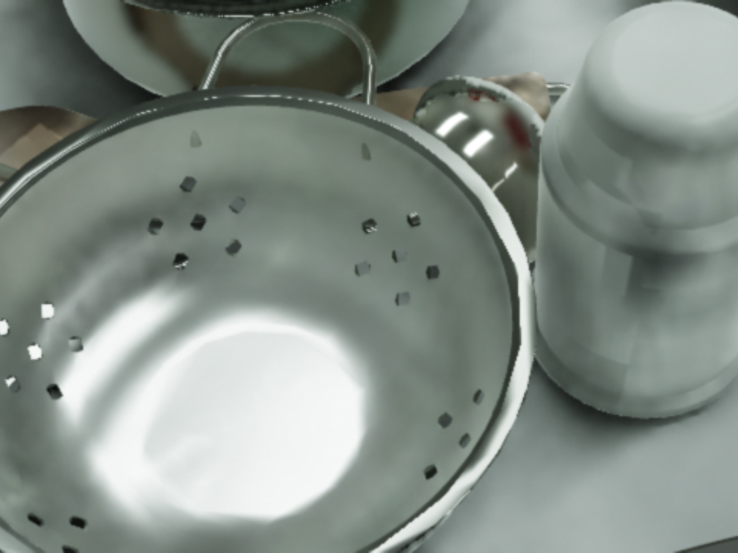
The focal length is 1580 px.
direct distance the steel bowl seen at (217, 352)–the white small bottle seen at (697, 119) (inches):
3.9
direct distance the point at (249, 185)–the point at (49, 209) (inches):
1.4
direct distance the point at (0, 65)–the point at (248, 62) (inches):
2.4
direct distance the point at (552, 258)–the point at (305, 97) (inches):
2.0
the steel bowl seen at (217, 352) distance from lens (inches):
11.1
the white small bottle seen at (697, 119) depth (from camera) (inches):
8.8
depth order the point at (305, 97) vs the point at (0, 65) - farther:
point at (0, 65)
